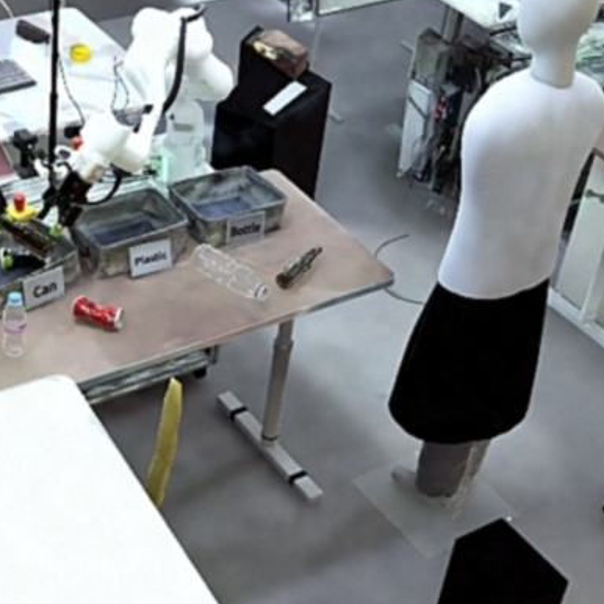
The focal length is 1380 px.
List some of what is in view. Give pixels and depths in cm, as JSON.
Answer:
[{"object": "can sign", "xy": [41, 284], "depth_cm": 347.2}, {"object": "gray fabric basket", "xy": [212, 194], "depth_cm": 398.1}, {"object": "clear plastic bottle", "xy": [235, 274], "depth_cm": 359.2}]

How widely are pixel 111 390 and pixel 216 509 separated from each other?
52.6 cm

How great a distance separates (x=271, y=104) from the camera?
5100mm

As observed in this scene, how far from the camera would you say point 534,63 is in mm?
3435

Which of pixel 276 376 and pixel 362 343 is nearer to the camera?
pixel 276 376

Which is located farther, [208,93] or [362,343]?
[362,343]

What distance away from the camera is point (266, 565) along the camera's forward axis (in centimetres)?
403.7

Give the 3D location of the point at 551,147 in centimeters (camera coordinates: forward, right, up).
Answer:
(346.4, 61.6, 38.0)

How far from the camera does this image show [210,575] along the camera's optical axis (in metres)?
3.98

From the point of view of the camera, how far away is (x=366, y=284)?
3.75 meters

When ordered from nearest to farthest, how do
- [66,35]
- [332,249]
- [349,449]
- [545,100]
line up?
[545,100] → [332,249] → [349,449] → [66,35]

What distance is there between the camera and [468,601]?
351.2 cm

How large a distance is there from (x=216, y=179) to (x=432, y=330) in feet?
2.49

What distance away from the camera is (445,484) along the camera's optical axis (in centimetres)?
421.0

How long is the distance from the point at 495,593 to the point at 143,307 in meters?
1.14

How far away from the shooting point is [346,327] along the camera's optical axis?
5008 mm

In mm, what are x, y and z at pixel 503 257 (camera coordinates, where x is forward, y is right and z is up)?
(3638, 524, 116)

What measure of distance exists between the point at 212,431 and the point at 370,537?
64.9 cm
